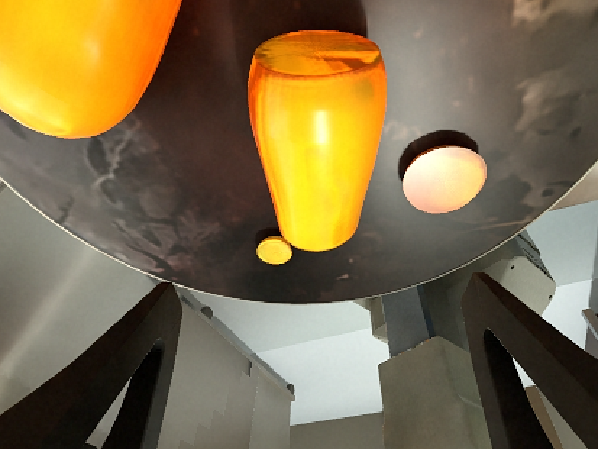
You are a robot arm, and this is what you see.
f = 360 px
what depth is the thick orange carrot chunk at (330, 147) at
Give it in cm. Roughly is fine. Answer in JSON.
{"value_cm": 14}
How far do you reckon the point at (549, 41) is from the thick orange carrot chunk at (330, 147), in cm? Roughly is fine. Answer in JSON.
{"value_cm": 11}
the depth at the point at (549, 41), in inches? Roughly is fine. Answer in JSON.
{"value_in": 6}
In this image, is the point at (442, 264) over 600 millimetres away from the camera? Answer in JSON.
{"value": false}
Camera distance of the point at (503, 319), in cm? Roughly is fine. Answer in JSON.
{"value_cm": 8}
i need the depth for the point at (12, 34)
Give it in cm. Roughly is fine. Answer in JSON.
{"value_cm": 12}
